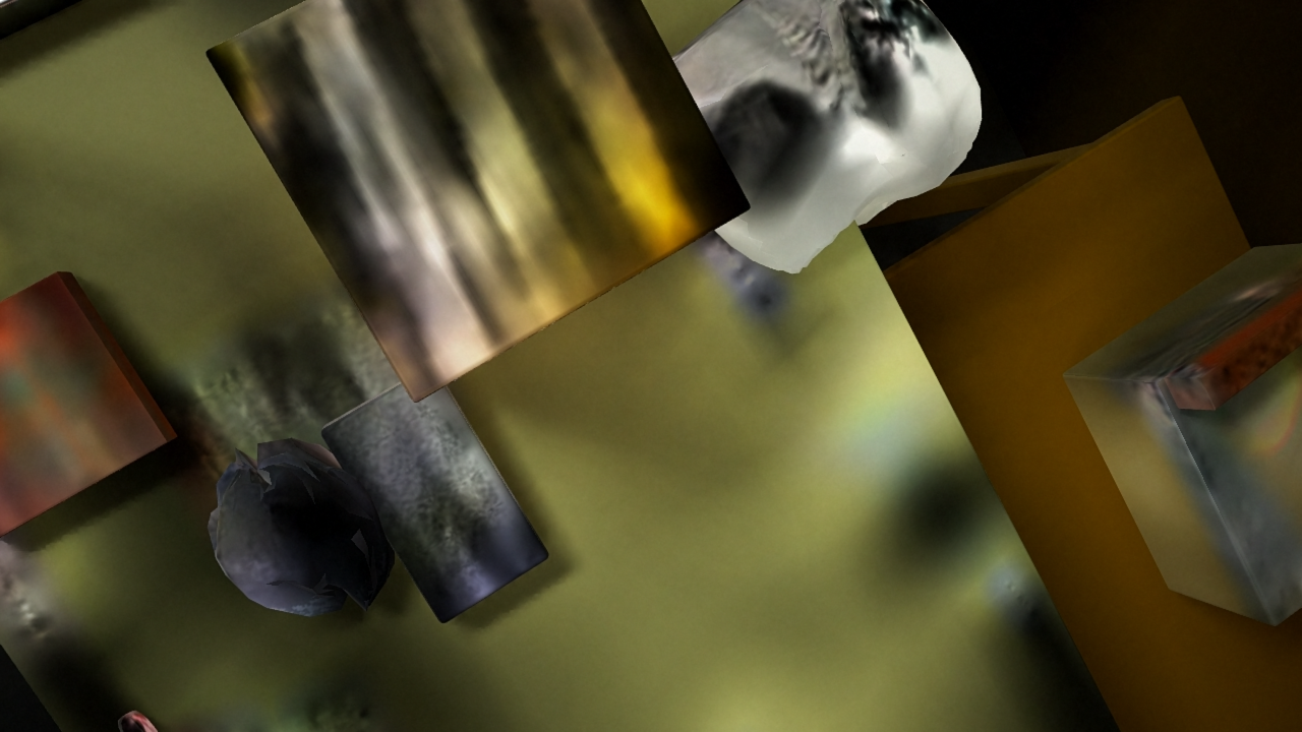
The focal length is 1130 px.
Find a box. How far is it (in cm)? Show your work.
Pixel: (515, 155)
Opposite edges: (309, 227), (654, 27)
Size in the image = √((654 − 309)² + (227 − 27)²) = 399 px
Actual size ≈ 18.7 cm
Depth = focal length × actual size / size in the image = 1130 × 18.7 / 399 = 53.0 cm
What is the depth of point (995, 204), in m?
1.069
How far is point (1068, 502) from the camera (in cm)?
108.5
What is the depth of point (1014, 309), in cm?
106.2
